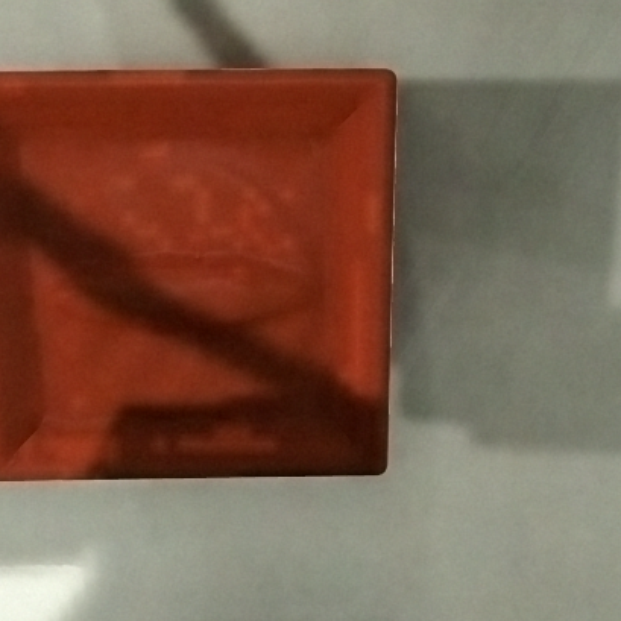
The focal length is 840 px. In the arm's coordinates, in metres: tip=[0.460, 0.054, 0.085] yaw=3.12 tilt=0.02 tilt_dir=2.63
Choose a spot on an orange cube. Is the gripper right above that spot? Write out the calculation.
Orange cube: at (208, 219)
Going straight down, the gripper lands at: (212, 467)
Offset right in the picture ≈ 0.000 m
Offset up in the picture ≈ 0.033 m
Picture right, in the arm's axes = (cos(yaw), sin(yaw)) = (cos(3.12), sin(3.12)) = (-1.000, 0.022)
Picture up, in the arm's axes = (-sin(yaw), cos(yaw)) = (-0.022, -1.000)
Move = offset right * picture right + offset up * picture up = 0.000 * (-1.000, 0.022) + 0.033 * (-0.022, -1.000) = (-0.001, -0.033) m
Goal = tip + move = (0.460, 0.054) + (-0.001, -0.033) = (0.459, 0.021) m
Length of the move = sqrt((-0.001)^2 + (-0.033)^2) = 0.033 m
Lined up (within 0.02 m)? 0.033 >= 0.02, so no
